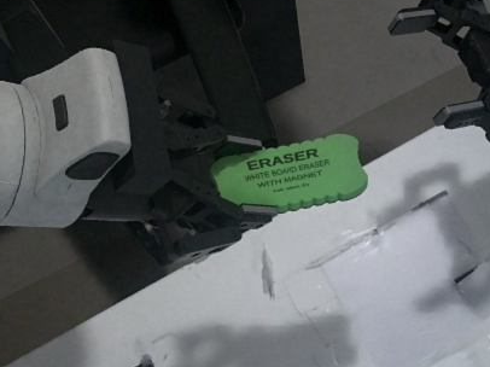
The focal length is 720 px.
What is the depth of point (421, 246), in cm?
84.5
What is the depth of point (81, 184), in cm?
42.8
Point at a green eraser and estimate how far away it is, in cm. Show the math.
Position in the image: (311, 163)
Endpoints: (282, 146), (296, 211)
Size in pixels = sqrt((296 - 282)**2 + (211 - 146)**2) = 66 px
True size ~ 5.5 cm
Distance = focal length * true size / size in pixels = 720 * 5.5 / 66 = 60.0 cm
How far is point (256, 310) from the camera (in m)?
0.845
